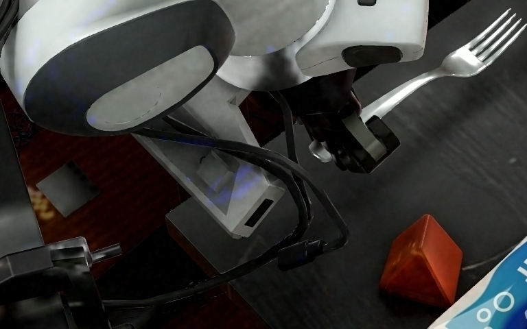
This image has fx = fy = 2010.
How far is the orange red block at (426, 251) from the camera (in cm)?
125.9
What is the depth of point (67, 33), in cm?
96.7
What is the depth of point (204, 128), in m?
1.09
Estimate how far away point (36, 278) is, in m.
1.01
